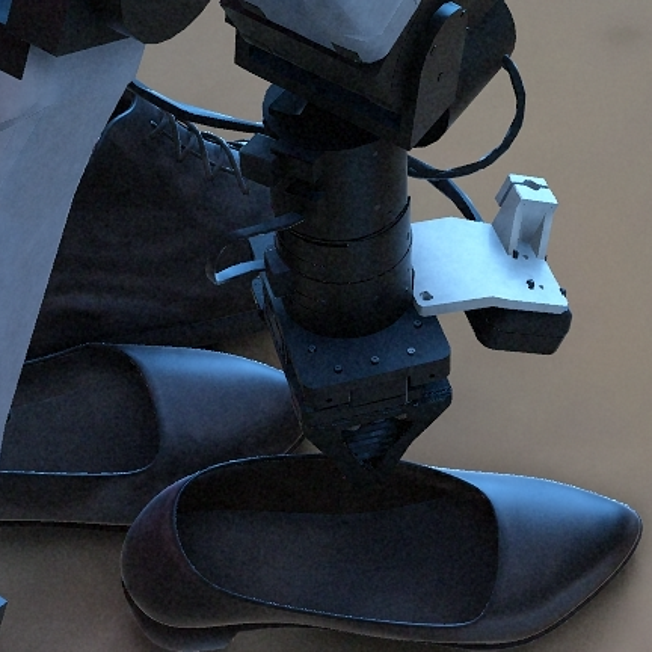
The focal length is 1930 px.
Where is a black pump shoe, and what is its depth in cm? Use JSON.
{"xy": [195, 583], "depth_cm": 84.2}
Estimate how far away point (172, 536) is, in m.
0.846
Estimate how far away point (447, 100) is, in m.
0.742
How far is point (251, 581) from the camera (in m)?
0.893
